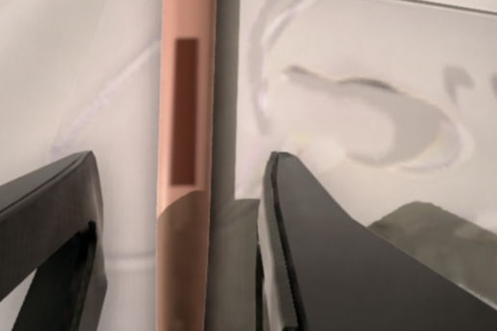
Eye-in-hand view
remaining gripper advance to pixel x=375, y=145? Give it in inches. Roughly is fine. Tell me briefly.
1 inch from the fingertips.
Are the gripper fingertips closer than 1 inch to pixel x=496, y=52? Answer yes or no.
No.
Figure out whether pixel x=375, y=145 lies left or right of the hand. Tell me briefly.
Hmm, right.
